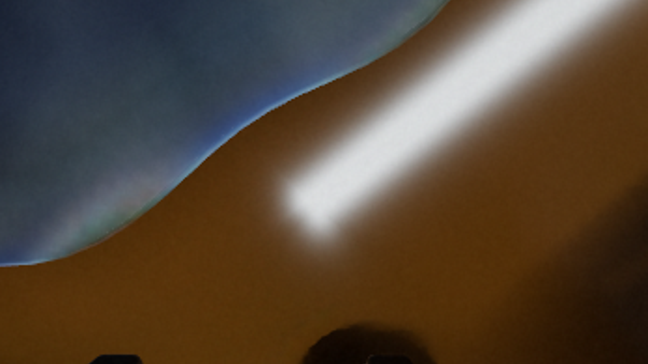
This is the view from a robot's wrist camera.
Looking at this photo, would you say the spot at 215,2 is nearer to the camera than the spot at 518,81?
yes

What distance separates the spot at 469,107 from the spot at 380,165?
1.6 centimeters

Estimate how far the spot at 4,322 lies from the spot at 215,2 in the physical scene.
6.9 centimeters

